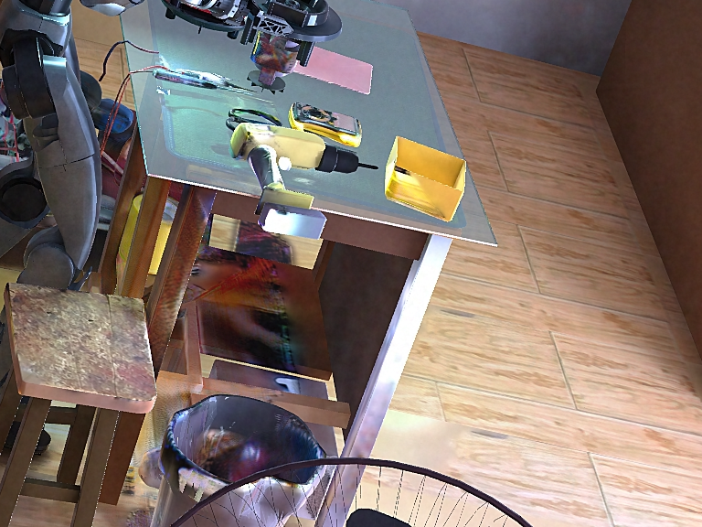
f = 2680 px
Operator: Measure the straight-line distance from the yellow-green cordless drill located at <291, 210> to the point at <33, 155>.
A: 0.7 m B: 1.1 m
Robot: A
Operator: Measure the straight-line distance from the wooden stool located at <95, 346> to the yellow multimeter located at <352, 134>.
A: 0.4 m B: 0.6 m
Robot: B
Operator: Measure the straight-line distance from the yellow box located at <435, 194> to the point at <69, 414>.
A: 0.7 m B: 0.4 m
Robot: A
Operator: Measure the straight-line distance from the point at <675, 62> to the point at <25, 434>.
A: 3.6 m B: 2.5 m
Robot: B
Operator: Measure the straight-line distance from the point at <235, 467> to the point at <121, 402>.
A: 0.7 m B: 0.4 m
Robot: B
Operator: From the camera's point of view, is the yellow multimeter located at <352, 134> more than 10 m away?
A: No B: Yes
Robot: A
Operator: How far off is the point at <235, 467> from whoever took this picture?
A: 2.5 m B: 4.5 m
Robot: B
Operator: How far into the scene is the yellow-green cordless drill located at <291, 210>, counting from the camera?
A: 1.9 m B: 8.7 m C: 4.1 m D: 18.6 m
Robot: C
